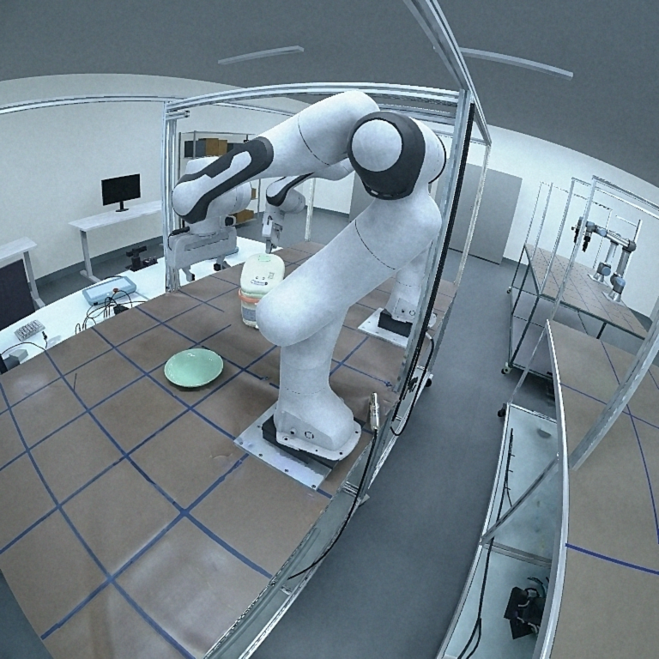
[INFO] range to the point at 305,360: 65 cm
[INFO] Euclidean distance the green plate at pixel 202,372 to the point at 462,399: 196 cm
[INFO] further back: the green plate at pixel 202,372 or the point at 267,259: The point at 267,259
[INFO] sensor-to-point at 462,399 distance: 231 cm
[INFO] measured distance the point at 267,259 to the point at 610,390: 169 cm
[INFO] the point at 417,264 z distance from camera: 122 cm
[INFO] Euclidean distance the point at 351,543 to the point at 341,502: 22 cm
